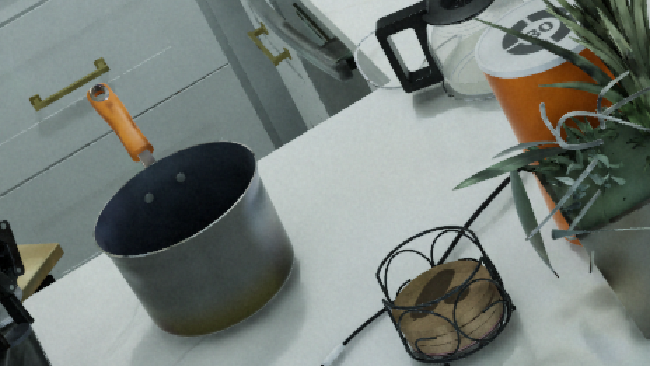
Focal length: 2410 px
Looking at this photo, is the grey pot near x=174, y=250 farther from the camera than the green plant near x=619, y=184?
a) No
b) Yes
b)
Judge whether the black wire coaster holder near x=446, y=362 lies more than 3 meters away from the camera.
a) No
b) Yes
a)
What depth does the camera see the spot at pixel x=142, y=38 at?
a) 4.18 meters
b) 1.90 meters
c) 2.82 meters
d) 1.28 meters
a)
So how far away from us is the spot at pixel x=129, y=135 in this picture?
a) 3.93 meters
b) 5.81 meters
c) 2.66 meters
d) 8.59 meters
c)
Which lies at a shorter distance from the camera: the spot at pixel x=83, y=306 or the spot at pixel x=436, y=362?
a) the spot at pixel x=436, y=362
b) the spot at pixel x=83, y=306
a)
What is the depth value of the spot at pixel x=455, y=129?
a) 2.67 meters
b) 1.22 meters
a)
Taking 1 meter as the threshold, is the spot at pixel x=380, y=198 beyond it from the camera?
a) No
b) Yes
b)
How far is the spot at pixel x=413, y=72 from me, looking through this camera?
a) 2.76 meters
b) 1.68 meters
a)
